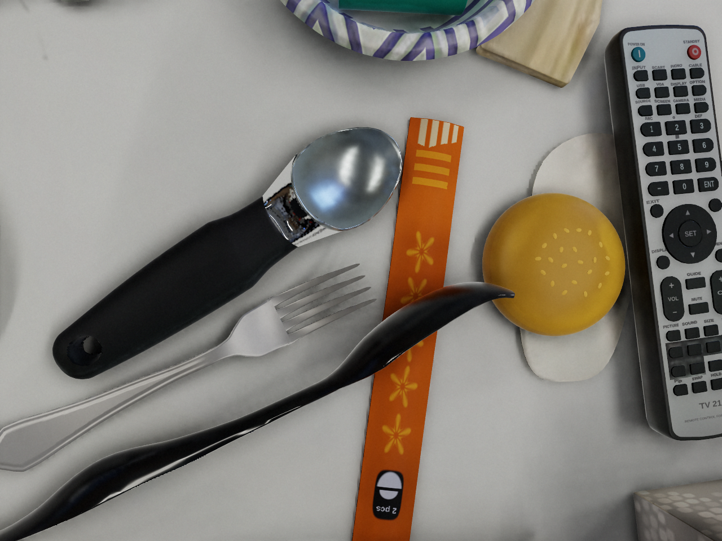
The black handled ice cream scoop at (317, 186) is how far from the camera? 268 millimeters.
Need to know if the surface at (395, 326) is further from the camera than the surface at (512, 164). (yes/no) No.
Does the surface at (357, 469) fall at a range of less than 560 millimeters from the camera? (yes/no) Yes.
